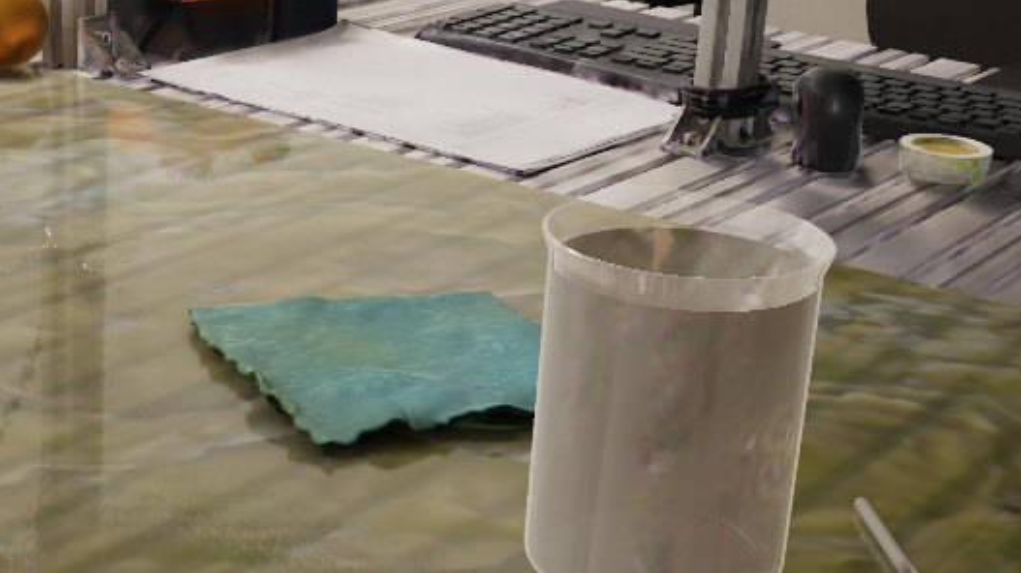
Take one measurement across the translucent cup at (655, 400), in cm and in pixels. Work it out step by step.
Actual size ≈ 8.7 cm
Endpoints: (536, 381), (801, 425)
Apparent size = √((801 − 536)² + (425 − 381)²) = 269 px
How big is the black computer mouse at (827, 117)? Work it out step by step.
Actual size ≈ 6.1 cm
Endpoints: (826, 173), (829, 67)
Apparent size = √((829 − 826)² + (173 − 67)²) = 106 px
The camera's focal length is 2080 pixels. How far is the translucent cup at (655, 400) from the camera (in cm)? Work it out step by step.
Distance from the camera = focal length × actual size ÷ apparent size = 2080 × 8.7 ÷ 269 = 67.3 cm
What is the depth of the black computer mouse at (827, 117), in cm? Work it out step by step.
Distance from the camera = focal length × actual size ÷ apparent size = 2080 × 6.1 ÷ 106 = 119.7 cm
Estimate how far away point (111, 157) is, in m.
1.160
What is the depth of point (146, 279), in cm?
97.0
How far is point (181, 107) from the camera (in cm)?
127.3
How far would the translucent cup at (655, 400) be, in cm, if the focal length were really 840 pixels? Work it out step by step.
Distance from the camera = focal length × actual size ÷ apparent size = 840 × 8.7 ÷ 269 = 27.2 cm
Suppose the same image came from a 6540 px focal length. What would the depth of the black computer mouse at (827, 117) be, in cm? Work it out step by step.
Distance from the camera = focal length × actual size ÷ apparent size = 6540 × 6.1 ÷ 106 = 376.4 cm
